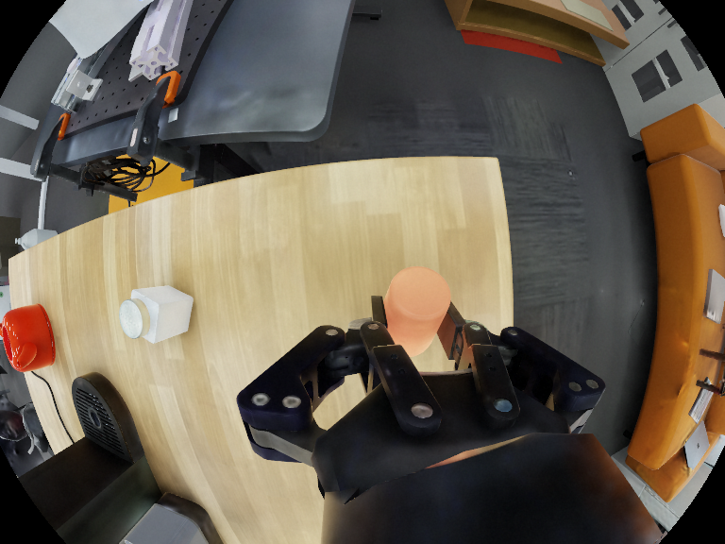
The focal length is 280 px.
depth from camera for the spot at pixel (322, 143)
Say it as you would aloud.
Nine hundred forty-six millimetres.
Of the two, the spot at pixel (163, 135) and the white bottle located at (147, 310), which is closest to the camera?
The white bottle located at (147, 310).
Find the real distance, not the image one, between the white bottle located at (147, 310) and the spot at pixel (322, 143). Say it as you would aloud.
Nine hundred thirty-one millimetres.
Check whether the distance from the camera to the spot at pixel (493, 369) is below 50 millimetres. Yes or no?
No.
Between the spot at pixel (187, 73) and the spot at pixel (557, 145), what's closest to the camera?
The spot at pixel (187, 73).
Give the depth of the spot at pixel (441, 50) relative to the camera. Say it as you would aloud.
Nine hundred nineteen millimetres.
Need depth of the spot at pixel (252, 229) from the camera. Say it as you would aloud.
Two hundred eighteen millimetres.
